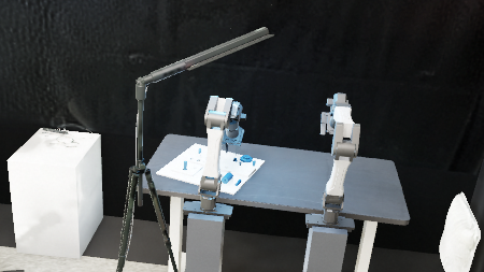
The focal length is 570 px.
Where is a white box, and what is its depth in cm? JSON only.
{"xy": [44, 203], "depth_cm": 301.4}
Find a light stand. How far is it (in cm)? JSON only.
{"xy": [141, 167], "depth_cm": 227.2}
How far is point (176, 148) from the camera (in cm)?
283.5
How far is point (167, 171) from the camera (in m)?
2.587
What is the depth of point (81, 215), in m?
3.097
